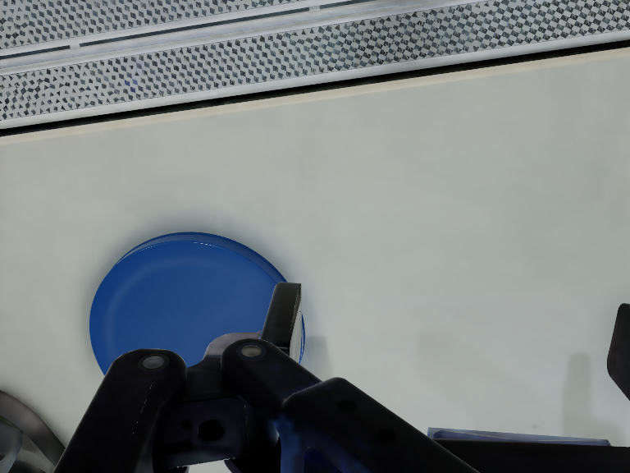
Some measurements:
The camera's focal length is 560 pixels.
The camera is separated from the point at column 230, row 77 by 34.5 centimetres.
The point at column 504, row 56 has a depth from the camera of 33.0 centimetres.
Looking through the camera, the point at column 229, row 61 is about 34.2 centimetres away.
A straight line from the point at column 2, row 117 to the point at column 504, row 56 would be 31.9 centimetres long.
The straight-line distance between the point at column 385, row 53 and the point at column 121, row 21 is 16.0 centimetres.
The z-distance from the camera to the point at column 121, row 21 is 33.7 centimetres.
